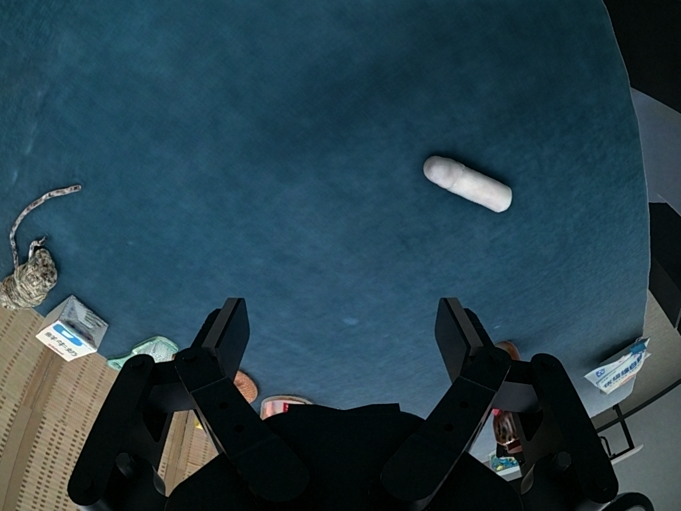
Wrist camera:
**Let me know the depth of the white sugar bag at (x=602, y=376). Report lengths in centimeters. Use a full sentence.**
The camera is separated from the white sugar bag at (x=602, y=376) by 43.7 centimeters.

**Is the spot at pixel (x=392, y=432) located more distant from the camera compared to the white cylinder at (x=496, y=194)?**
no

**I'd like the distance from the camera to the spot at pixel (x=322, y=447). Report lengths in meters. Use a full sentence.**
In camera coordinates, the spot at pixel (x=322, y=447) has a depth of 0.072 meters.

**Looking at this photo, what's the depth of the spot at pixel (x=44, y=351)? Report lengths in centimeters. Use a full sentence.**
From the viewpoint of this photo, the spot at pixel (x=44, y=351) is 63.2 centimeters away.

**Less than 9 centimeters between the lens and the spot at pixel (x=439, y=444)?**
yes

